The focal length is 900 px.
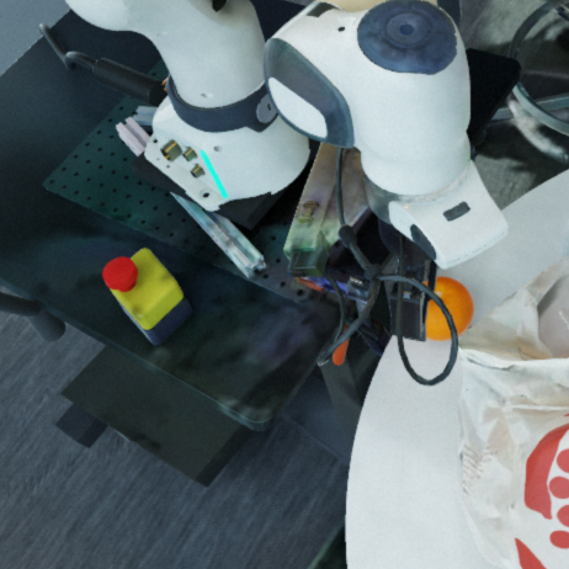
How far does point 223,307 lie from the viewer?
1058 millimetres

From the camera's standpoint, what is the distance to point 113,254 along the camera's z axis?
1.148 meters

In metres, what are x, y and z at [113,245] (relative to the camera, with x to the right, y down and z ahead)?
(-0.220, -0.050, 1.156)

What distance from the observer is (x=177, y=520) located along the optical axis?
1.841m

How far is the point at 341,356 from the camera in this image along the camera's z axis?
3.787 ft

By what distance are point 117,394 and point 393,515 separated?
0.976 m

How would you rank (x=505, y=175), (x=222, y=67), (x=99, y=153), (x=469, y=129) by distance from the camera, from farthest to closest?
(x=505, y=175) > (x=99, y=153) > (x=469, y=129) > (x=222, y=67)

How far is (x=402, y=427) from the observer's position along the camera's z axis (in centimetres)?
98.3

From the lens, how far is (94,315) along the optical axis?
3.596ft

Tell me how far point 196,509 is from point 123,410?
262 millimetres

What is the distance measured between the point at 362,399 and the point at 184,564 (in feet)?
1.987

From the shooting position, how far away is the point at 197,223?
3.707ft

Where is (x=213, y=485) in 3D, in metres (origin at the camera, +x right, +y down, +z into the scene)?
(-0.147, 0.416, 1.868)

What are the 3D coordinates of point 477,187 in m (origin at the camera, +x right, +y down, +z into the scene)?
(0.155, -0.078, 0.726)

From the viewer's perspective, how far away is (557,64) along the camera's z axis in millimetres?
2345

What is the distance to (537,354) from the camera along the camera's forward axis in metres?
0.912

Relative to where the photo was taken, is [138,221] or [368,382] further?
[368,382]

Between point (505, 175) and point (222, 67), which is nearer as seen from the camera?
point (222, 67)

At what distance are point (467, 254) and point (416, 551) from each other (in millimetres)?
345

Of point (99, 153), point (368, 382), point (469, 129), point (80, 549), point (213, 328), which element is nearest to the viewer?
point (213, 328)

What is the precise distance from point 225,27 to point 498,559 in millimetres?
566

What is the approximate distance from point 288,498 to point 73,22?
992mm

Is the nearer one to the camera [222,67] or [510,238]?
[222,67]
